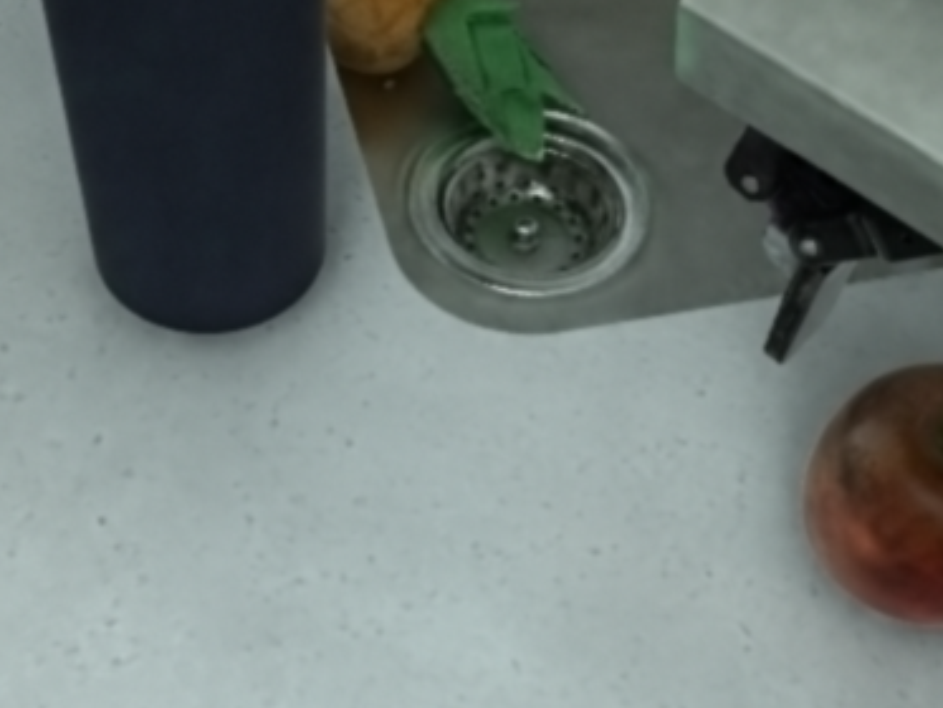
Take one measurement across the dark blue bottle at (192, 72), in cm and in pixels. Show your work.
Actual size: about 6.9 cm
Opposite edges: (55, 72), (326, 72)
Size in the image = 326 - 55 = 271 px
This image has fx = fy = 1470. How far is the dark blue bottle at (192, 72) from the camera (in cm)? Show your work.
Distance from the camera = focal length * actual size / size in the image = 1470 * 6.9 / 271 = 37.4 cm
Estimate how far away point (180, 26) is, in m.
0.34
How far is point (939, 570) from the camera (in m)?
0.36
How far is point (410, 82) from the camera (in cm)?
71.2
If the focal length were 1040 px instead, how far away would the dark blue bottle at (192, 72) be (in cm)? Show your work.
Distance from the camera = focal length * actual size / size in the image = 1040 * 6.9 / 271 = 26.5 cm
